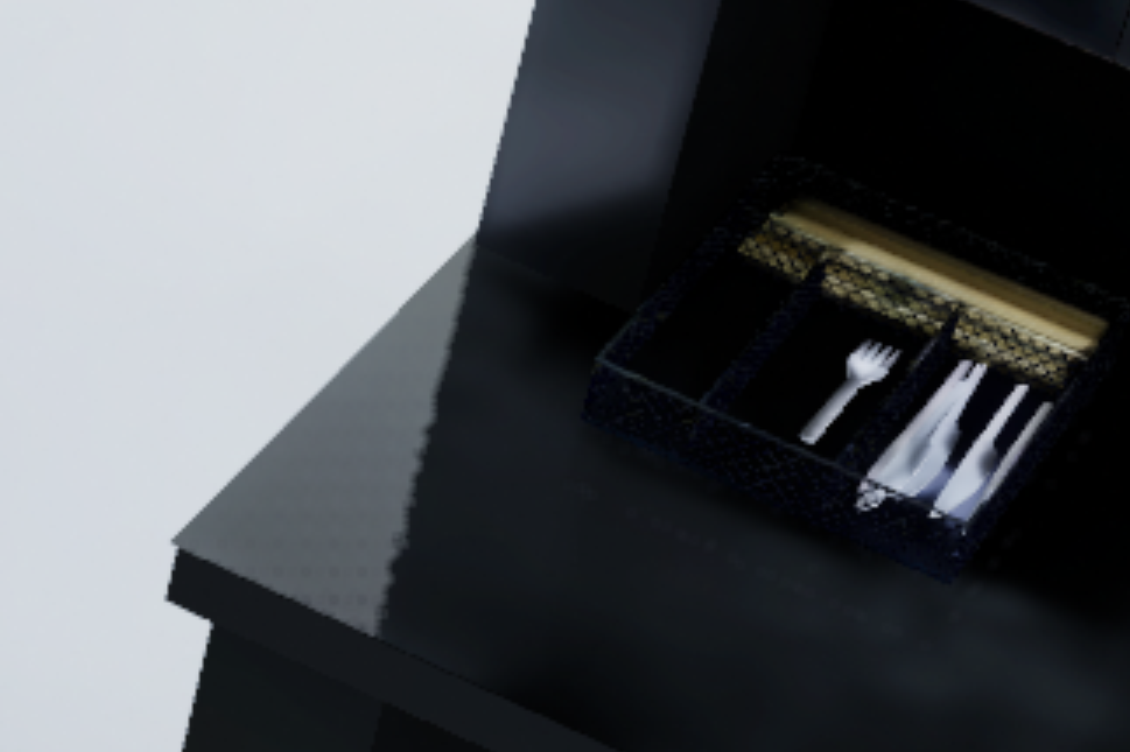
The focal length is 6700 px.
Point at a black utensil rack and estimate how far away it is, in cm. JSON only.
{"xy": [662, 376], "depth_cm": 412.1}
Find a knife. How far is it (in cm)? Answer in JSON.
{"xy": [981, 470], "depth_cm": 411.9}
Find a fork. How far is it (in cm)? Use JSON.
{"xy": [865, 376], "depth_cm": 417.3}
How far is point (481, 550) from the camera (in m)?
3.938
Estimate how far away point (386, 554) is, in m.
3.912
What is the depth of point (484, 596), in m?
3.903
